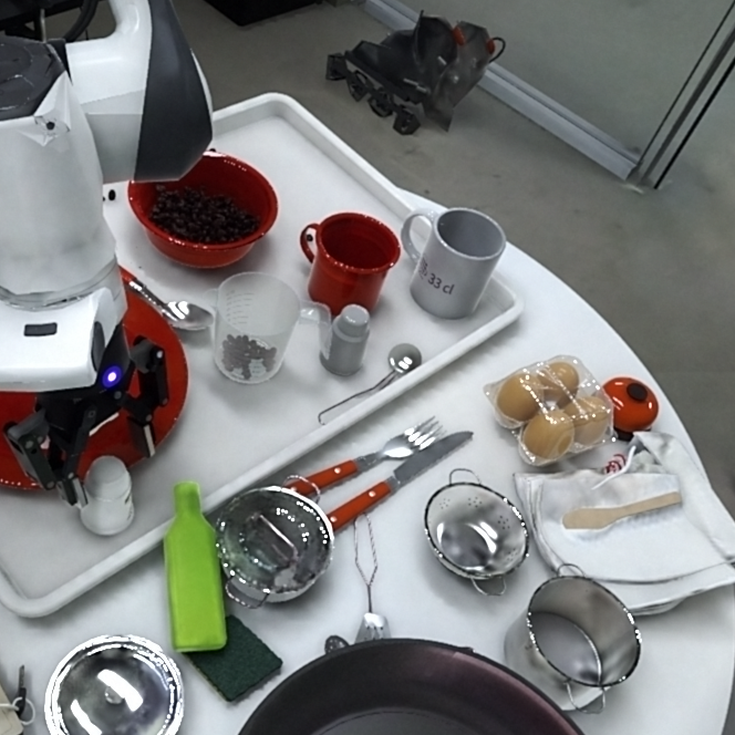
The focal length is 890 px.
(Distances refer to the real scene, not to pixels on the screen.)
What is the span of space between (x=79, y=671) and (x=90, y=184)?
0.359 meters

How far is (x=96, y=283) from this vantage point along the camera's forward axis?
56.2 centimetres

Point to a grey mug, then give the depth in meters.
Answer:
[462,239], 1.022 meters

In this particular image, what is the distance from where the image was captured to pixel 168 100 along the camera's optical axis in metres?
0.583

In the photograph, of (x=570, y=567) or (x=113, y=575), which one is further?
(x=570, y=567)

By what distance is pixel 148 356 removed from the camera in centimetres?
68.8

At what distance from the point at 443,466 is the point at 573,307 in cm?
31.2

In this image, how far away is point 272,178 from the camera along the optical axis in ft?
3.605

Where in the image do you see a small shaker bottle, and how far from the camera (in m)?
[111,515], 0.724 m

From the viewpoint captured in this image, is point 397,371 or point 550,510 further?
point 397,371

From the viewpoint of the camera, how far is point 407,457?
0.882 m

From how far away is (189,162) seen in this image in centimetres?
62.1

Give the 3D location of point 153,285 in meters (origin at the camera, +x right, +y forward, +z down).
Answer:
(-0.229, 0.940, -0.088)

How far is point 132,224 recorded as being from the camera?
0.991 metres

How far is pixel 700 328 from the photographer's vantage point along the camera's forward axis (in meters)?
2.275

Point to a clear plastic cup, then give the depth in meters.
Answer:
[245,349], 0.833 meters

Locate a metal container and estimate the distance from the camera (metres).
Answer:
(579,641), 0.797 metres

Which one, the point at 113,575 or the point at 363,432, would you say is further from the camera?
the point at 363,432

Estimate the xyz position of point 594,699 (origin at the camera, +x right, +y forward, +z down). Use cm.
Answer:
(19.4, 76.6, 28.4)

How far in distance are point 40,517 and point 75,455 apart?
0.114m

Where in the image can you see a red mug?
(343, 277)

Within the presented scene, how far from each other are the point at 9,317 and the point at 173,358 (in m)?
0.310

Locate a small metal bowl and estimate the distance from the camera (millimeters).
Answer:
(465, 536), 831 millimeters
